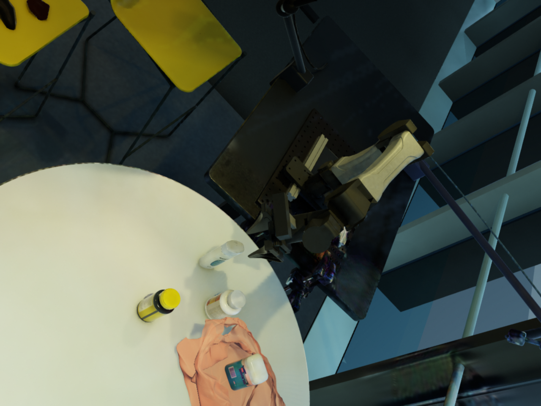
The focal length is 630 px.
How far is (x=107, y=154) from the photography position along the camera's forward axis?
2690 millimetres

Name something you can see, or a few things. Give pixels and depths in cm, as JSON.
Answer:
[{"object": "yellow seat", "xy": [173, 48], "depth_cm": 216.9}, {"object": "container", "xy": [252, 374], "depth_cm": 130.0}, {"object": "white bottle", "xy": [207, 262], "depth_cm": 141.8}]

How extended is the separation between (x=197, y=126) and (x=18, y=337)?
2.043 m

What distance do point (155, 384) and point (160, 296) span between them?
0.186 m

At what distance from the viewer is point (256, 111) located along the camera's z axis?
1.809 meters

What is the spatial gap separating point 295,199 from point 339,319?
1.555m

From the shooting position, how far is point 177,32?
7.294 ft

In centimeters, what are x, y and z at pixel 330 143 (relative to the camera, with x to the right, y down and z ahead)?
(18.7, -18.4, 193.9)

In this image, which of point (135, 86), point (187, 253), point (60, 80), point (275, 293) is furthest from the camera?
point (135, 86)

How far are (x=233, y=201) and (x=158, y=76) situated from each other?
161.3 cm

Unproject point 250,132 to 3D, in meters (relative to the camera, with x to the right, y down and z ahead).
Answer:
(-0.055, -0.198, 1.760)

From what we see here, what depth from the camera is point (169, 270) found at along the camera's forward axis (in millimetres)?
1385

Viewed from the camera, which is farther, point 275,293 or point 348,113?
point 348,113

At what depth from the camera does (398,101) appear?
2.300 m

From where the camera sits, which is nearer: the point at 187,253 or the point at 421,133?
the point at 187,253

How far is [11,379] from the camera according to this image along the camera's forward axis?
1102 mm

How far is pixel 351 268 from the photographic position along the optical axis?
70.58 inches

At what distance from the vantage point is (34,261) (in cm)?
120.6
